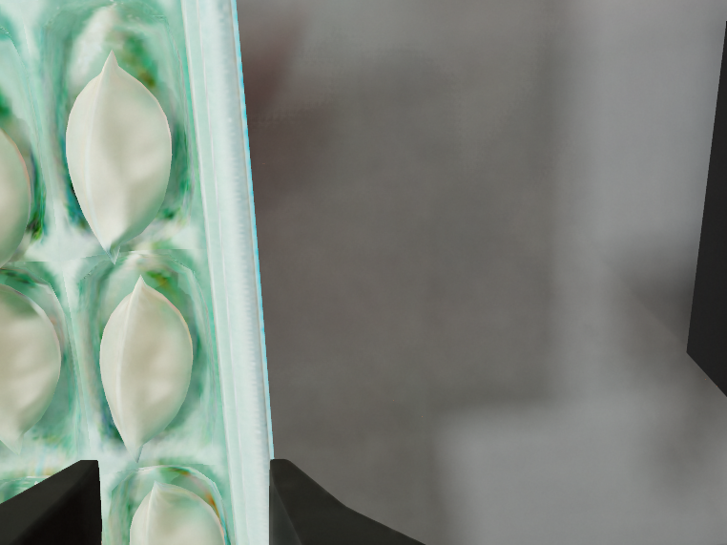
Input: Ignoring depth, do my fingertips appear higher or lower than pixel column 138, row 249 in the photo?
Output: lower
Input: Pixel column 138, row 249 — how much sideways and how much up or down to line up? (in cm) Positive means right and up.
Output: (-1.7, +0.1)
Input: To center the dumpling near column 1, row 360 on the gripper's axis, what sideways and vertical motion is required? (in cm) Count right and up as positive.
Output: (-5.1, -2.6)
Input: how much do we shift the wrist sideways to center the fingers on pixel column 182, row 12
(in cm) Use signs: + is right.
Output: -0.5
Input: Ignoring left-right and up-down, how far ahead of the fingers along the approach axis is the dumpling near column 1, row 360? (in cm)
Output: 10.1
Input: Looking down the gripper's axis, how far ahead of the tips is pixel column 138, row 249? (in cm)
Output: 11.0
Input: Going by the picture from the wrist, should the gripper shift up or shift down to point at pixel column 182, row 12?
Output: up
